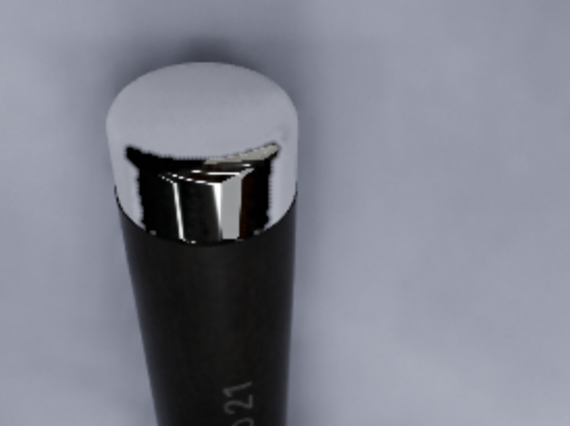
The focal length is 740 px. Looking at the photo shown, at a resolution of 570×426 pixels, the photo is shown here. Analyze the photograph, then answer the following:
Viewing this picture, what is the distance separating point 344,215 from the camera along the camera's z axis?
0.316 feet

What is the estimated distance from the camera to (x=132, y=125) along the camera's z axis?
0.228 feet

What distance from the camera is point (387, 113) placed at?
8.8cm

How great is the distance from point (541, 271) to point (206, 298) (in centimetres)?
5.2

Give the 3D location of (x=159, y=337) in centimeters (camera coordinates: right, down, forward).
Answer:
(-1.4, 1.4, 8.2)

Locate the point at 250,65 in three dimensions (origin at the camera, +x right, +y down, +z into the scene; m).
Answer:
(-0.004, -0.016, 0.084)

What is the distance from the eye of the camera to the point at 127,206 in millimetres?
72

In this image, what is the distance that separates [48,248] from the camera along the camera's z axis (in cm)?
9.8

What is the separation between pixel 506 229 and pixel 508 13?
29 mm

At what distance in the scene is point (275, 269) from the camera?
7.7cm

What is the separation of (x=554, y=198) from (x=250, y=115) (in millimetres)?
45

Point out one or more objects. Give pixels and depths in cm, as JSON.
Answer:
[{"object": "black comb", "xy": [215, 129], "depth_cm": 6.9}]

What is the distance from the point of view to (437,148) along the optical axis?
0.09m

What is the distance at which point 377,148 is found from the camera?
9.1 cm
